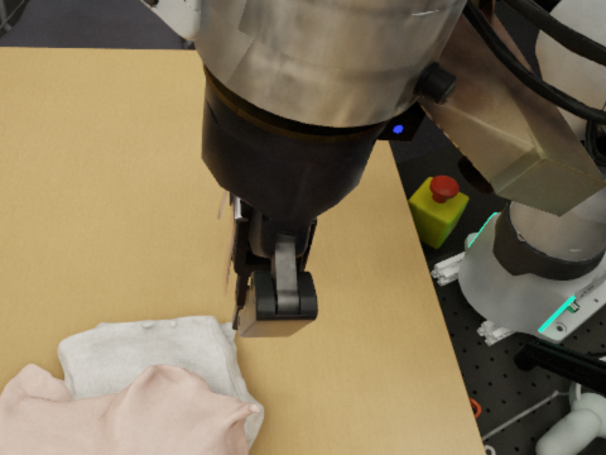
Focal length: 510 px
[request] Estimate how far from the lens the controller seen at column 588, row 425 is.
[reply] 61.6 cm.
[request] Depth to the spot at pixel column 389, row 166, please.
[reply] I'd estimate 80.6 cm.
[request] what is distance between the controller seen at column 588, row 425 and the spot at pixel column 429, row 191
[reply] Somewhere around 36.7 cm.
